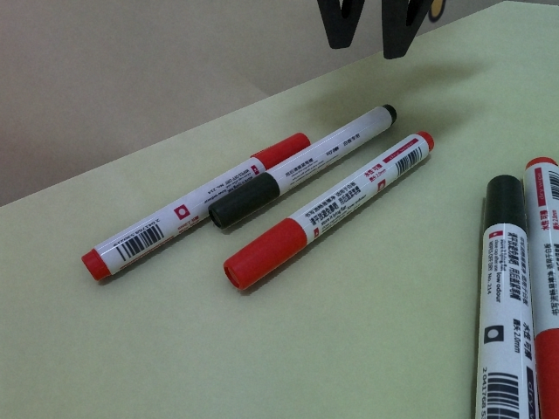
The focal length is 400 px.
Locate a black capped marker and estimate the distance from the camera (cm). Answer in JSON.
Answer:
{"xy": [349, 140], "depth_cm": 23.3}

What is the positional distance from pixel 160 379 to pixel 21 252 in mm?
122

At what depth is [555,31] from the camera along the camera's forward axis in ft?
1.170

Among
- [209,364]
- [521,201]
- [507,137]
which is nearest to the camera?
[209,364]

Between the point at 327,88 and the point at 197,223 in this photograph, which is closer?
the point at 197,223

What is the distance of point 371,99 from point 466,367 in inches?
8.44

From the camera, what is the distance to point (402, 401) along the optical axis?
126 mm

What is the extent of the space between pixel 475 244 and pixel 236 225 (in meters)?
0.113

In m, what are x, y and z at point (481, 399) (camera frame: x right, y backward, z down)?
(0.058, -0.113, 0.054)

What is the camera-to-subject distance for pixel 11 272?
19.9cm

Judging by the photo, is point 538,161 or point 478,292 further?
point 538,161

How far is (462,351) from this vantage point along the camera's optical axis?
0.448 ft

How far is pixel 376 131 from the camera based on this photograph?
0.245 meters

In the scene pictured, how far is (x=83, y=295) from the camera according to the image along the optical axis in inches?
7.11

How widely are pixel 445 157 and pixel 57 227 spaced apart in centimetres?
22.5

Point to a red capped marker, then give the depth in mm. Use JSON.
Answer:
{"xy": [374, 171], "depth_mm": 200}

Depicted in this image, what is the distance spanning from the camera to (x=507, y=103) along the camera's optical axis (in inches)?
10.50

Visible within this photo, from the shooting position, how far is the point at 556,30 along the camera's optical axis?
1.179 feet

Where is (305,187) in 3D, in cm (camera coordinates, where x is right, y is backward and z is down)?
(1.4, -22.3, -1.3)
